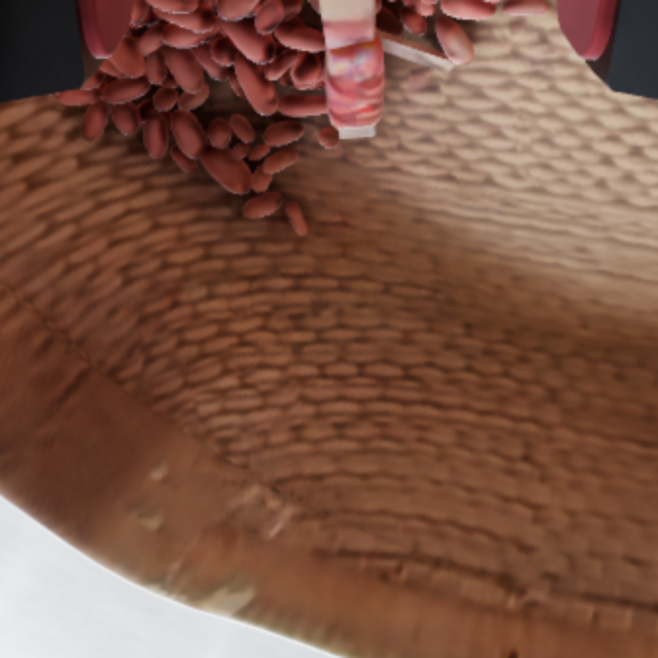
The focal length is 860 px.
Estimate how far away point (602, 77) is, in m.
0.137
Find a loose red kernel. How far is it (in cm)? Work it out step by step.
Pixel: (455, 40)
Edge pixels: (443, 17), (467, 64)
Size in the image = √((467 − 443)² + (64 − 17)²) = 53 px
Physical size ≈ 1.6 cm
Distance = focal length × physical size / size in the image = 860 × 1.6 / 53 = 26.0 cm
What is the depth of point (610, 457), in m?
0.329
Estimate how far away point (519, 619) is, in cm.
30.4
